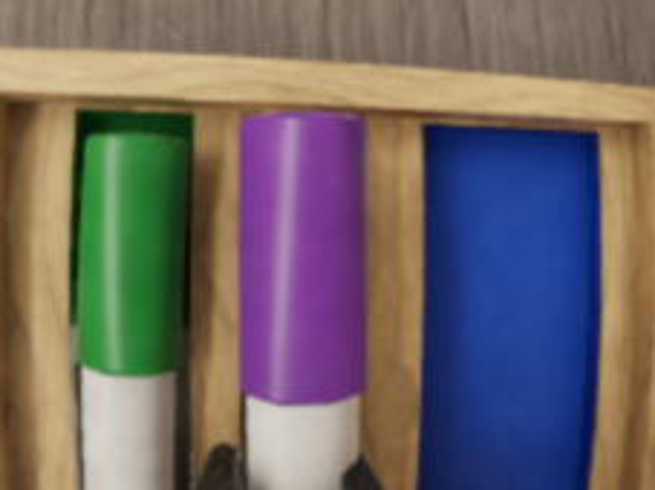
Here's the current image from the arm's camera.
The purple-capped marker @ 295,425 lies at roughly 8.6 cm from the camera.
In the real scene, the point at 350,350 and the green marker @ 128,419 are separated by 4.1 cm, point to point.
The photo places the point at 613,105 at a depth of 12.4 cm.
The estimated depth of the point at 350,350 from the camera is 8.7 cm.
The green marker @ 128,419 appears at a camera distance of 10.0 cm.
